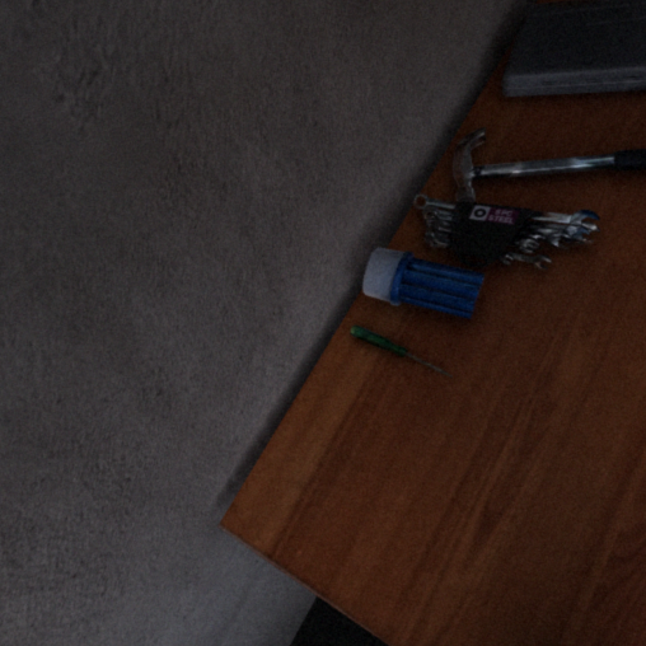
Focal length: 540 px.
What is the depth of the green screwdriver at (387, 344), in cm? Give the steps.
True size: about 11.9 cm
Endpoints: (351, 328), (452, 375)
Size in the image = sqrt((452 - 351)^2 + (375 - 328)^2) = 111 px
Distance from the camera = focal length * true size / size in the image = 540 * 11.9 / 111 = 57.9 cm
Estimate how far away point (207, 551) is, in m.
0.631
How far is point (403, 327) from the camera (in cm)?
60.4
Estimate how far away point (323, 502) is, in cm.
55.0
